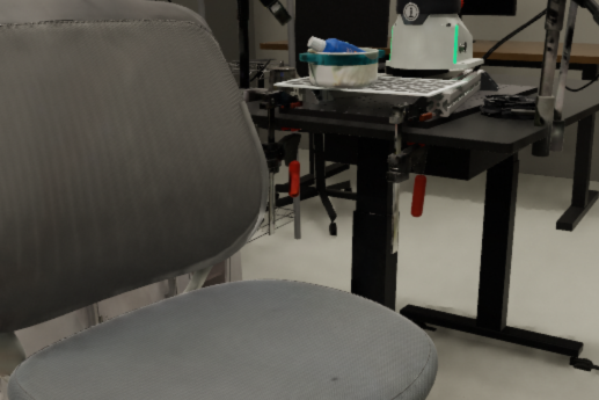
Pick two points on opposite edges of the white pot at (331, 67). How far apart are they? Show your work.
True size ~ 11.8 cm
Edges: (309, 67), (377, 67)
Size in pixels = 377 - 309 = 68 px
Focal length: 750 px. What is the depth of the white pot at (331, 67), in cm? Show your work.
Depth = focal length * true size / size in pixels = 750 * 11.8 / 68 = 130.1 cm
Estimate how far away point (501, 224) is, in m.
2.086
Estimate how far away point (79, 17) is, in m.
1.092
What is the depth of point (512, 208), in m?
2.084
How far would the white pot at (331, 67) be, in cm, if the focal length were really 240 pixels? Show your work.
Depth = focal length * true size / size in pixels = 240 * 11.8 / 68 = 41.6 cm
